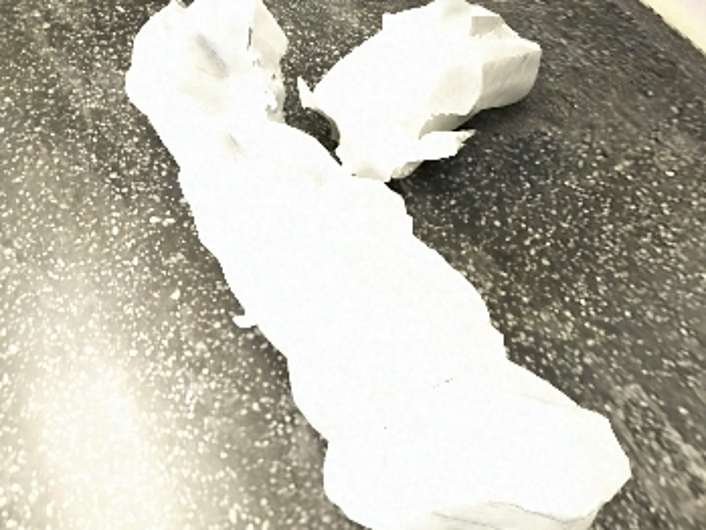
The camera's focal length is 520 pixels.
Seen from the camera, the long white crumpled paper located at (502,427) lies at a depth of fifteen centimetres.
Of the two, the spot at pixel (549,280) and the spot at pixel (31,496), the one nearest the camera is the spot at pixel (31,496).
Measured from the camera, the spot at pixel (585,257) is twenty-seven centimetres away.
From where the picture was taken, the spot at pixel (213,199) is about twenty centimetres away.
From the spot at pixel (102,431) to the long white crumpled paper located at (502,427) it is fourteen centimetres.
